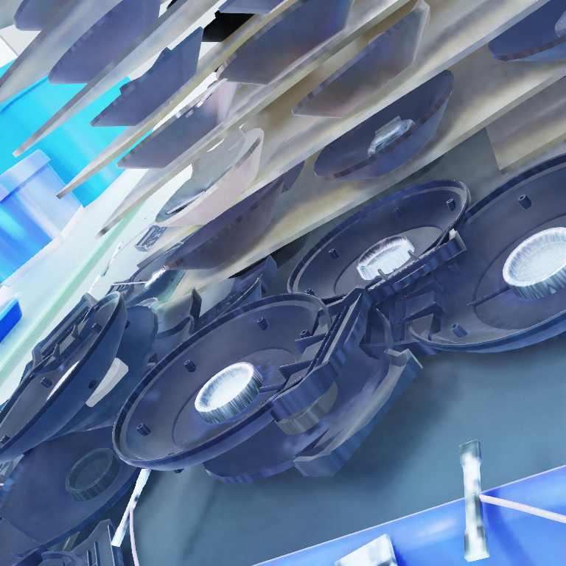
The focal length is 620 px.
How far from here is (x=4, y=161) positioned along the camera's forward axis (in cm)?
208.0

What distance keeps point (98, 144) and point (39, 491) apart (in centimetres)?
190.8

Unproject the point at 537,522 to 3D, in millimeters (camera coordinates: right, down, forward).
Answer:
(62, 58, 151)

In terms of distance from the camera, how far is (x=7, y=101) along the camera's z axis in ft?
6.248

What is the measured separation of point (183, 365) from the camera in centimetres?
33.6

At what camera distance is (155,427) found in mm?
305

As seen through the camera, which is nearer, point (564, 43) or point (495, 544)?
point (495, 544)

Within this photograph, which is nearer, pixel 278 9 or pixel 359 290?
pixel 359 290

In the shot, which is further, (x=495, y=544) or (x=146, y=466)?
(x=146, y=466)

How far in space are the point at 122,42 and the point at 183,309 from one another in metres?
0.181

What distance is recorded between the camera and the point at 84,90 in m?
0.394

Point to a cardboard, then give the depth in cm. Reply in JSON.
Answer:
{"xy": [149, 35], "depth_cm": 36.6}

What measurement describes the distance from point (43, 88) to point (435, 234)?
1981 mm

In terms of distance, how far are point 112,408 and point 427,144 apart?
24.3 cm

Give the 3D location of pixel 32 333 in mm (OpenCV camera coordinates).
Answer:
(-385, 77, 955)

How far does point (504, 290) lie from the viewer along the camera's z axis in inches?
10.64

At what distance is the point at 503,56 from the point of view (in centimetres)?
33.3

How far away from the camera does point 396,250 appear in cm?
34.1
